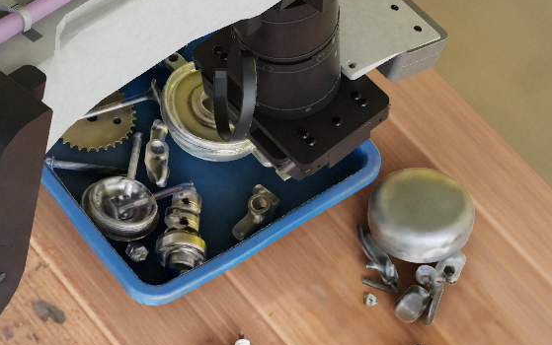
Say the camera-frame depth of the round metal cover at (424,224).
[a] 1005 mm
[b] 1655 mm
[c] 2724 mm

a

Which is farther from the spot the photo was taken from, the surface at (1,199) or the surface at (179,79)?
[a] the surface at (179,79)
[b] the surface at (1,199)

a

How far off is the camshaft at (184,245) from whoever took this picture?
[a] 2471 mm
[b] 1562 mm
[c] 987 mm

c

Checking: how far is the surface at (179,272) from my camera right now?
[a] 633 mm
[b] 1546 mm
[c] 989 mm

c

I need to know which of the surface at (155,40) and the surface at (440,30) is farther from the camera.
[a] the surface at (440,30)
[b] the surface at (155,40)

a

